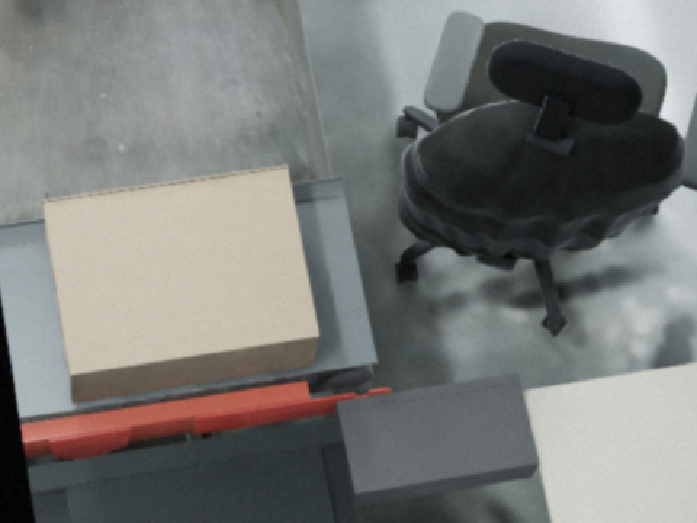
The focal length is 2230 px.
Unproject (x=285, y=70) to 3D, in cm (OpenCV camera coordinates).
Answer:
(-13.2, -39.9, 466.8)

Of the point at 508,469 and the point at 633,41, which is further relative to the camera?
the point at 633,41

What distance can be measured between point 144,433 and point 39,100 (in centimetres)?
73.1

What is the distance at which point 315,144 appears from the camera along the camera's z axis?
15.143 ft

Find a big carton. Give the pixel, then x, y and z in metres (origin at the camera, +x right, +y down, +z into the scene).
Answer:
(195, 288), at (-0.291, 0.051, 4.244)

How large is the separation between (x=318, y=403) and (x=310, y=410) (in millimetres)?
41

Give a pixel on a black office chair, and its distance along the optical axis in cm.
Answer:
(514, 137), 434.3 cm

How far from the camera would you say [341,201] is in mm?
4516

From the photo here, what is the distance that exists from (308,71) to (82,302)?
795mm

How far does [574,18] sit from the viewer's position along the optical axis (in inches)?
224.75

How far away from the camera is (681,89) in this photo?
18.570ft

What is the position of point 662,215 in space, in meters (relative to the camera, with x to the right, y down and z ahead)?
(0.778, -0.113, 5.519)

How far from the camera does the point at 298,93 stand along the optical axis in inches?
183.11

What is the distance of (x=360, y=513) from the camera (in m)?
5.151

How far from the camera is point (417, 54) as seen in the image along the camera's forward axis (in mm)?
5624

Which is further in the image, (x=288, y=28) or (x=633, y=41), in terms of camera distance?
(x=633, y=41)

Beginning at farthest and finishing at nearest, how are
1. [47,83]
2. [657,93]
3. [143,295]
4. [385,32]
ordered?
[385,32] > [657,93] > [47,83] > [143,295]

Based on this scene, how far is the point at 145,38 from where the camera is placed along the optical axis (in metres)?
4.665

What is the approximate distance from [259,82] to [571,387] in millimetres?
905
